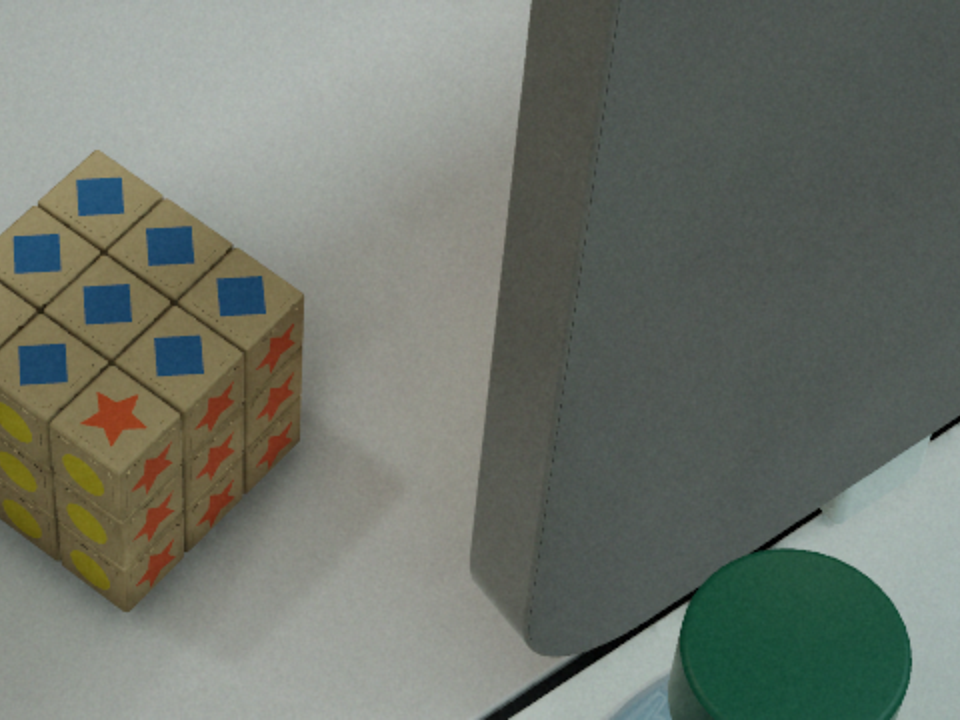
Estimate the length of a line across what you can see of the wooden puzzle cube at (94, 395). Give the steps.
Physical size ≈ 7.7 cm
Edges: (2, 519), (217, 232)
Apparent size = √((217 − 2)² + (519 − 232)²) = 359 px
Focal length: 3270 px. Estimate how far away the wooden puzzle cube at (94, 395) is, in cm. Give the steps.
Distance from the camera = focal length × physical size ÷ apparent size = 3270 × 7.7 ÷ 359 = 70.1 cm
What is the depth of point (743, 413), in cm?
61.3
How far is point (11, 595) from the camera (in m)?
0.674
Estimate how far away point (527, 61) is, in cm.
50.0
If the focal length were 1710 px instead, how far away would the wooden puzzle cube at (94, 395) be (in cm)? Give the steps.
Distance from the camera = focal length × physical size ÷ apparent size = 1710 × 7.7 ÷ 359 = 36.7 cm
